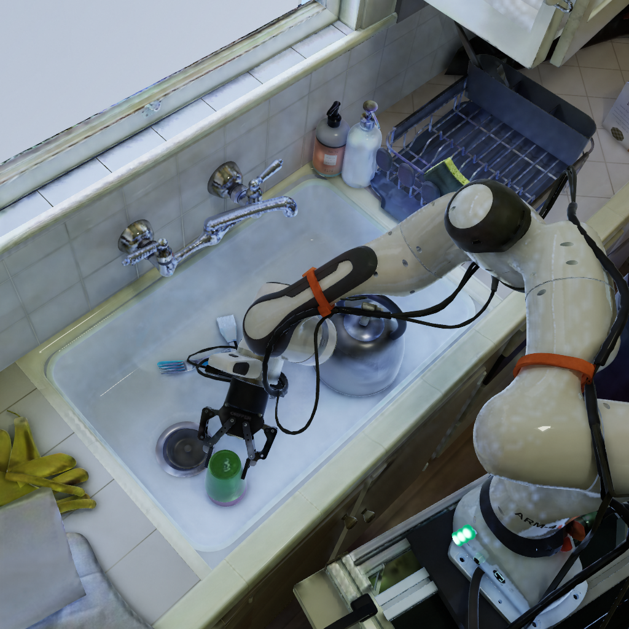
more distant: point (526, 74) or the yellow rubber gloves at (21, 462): Point (526, 74).
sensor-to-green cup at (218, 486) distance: 4.3 feet.
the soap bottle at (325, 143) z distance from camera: 4.9 feet.
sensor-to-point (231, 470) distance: 4.3 feet.
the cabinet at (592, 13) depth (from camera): 4.3 feet.
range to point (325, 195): 5.3 feet.
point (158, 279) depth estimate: 4.7 feet.
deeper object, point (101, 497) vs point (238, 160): Point (238, 160).
